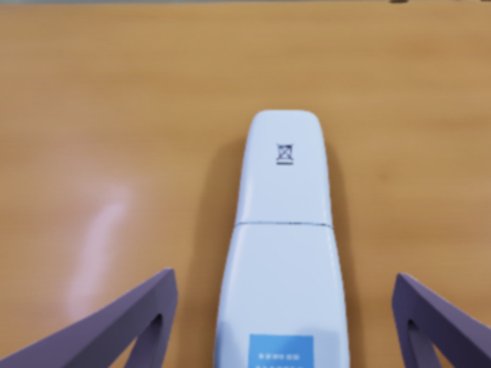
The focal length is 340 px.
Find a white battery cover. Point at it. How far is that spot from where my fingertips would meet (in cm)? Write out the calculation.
Where the fingertips would meet: pixel (284, 285), depth: about 11.6 cm
White battery cover: pixel (289, 185), depth: about 15.5 cm
Forward = object depth - fingertip depth = 15.5 - 11.6 = 3.9 cm
Right of the fingertips: about 0.3 cm
Down from the fingertips: about -3.4 cm
Total distance = sqrt(forward^2 + right^2 + down^2) = sqrt(3.9^2 + 0.3^2 + (-3.4)^2) = 5.2 cm
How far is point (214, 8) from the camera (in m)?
0.274
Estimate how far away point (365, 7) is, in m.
0.273
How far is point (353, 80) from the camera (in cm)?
22.7
